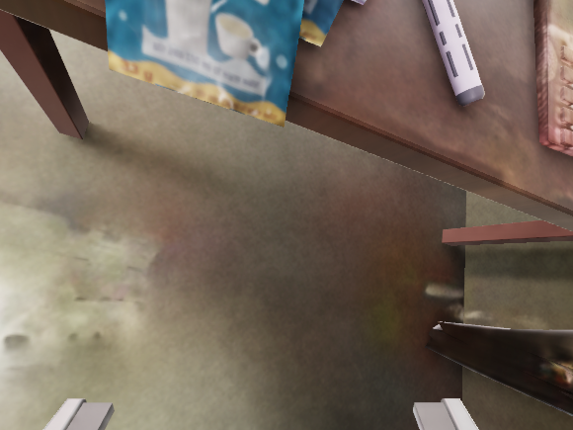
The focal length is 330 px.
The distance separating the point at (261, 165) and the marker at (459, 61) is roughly 753 mm.
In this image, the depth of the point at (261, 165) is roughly 941 mm.
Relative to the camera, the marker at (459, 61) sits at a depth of 213 mm.
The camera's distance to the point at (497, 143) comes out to 239 mm.
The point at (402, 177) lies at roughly 1138 mm from the camera.
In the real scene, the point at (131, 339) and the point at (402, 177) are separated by 943 mm, point to point.
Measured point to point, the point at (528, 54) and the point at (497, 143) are 99 mm apart.
